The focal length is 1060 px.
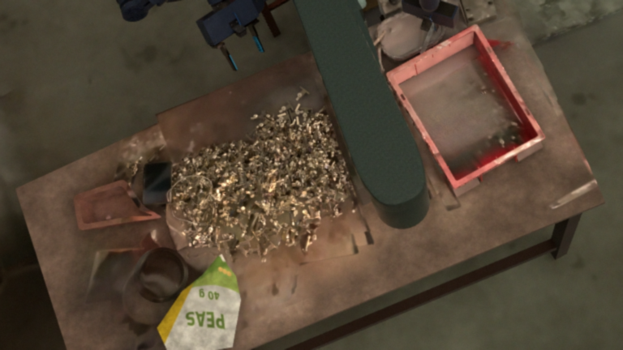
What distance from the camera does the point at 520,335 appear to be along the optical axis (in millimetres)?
3841

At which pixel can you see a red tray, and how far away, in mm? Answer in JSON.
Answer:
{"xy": [122, 208], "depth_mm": 3284}

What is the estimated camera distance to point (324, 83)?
2579mm

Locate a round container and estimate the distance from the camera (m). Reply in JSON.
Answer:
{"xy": [154, 271], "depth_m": 3.214}

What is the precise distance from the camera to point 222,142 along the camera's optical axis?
329.4 centimetres

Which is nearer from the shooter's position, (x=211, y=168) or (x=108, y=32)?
(x=211, y=168)

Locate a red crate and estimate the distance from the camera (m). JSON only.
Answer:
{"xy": [474, 117], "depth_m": 3.150}

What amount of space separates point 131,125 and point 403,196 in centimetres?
207.3

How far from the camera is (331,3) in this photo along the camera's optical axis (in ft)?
8.622

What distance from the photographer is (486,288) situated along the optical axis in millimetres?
3904

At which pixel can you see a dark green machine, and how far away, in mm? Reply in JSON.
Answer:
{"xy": [363, 120], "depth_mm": 2535}

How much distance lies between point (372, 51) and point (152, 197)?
92.6cm

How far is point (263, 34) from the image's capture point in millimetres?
4313

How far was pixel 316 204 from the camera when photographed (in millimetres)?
3167

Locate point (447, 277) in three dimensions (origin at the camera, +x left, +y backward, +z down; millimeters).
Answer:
(-503, -3937, 380)

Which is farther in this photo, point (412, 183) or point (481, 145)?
point (481, 145)

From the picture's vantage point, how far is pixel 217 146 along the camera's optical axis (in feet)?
10.742

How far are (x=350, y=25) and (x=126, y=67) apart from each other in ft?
6.441

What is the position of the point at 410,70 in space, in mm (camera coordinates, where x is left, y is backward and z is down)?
(-293, -3159, -312)

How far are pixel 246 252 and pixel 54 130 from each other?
1508 millimetres

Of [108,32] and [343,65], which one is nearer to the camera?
[343,65]
